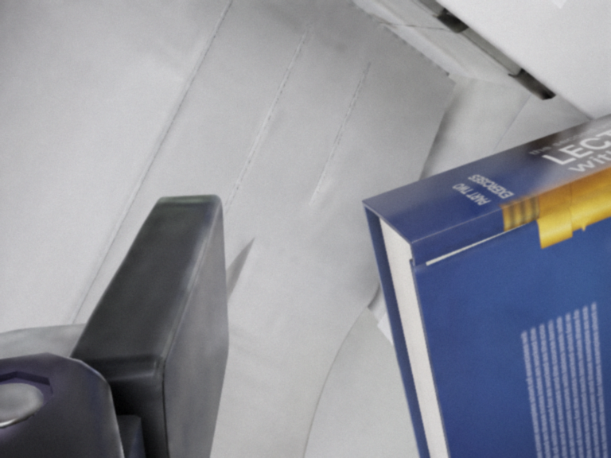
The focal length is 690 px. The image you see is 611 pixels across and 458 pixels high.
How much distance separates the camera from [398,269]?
0.854ft

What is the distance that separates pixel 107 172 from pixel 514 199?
161 mm

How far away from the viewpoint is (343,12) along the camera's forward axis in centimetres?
33.7

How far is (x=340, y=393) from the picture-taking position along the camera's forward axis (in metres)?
0.932

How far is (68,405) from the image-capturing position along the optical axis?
0.038 metres

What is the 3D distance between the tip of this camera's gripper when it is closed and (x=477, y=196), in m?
0.156

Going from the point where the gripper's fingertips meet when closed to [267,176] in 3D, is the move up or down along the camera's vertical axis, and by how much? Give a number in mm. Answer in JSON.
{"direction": "up", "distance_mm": 28}

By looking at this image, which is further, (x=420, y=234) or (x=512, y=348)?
(x=512, y=348)

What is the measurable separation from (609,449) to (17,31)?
0.290 metres

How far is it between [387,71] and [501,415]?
17.6 centimetres

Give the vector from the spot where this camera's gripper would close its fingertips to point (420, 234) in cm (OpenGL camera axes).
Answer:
(2.2, 0.2, -13.5)

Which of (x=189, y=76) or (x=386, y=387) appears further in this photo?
(x=386, y=387)

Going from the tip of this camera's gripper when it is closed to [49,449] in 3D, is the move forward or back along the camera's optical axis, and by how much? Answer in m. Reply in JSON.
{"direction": "back", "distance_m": 0.053}

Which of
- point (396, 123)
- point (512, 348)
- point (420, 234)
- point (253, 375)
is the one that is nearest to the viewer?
point (420, 234)

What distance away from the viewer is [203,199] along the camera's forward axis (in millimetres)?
78

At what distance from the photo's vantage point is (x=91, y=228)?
0.279m

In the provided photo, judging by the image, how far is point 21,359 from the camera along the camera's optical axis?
0.140 feet

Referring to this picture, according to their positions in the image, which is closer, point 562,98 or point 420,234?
point 420,234

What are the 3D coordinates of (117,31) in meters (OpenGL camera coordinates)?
(-0.078, 0.082, -0.289)

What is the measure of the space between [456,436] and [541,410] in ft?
0.117

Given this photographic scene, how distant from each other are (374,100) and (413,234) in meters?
0.135

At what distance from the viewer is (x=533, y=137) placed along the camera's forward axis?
322mm

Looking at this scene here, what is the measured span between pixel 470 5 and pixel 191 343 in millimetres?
222

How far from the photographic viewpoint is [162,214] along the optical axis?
7.4 cm

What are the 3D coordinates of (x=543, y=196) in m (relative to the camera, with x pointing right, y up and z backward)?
(0.079, 0.011, -0.229)

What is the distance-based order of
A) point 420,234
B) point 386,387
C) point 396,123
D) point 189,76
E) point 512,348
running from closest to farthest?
point 420,234 < point 512,348 < point 189,76 < point 396,123 < point 386,387

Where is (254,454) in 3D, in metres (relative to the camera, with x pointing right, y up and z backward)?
(-0.022, -0.100, -0.309)
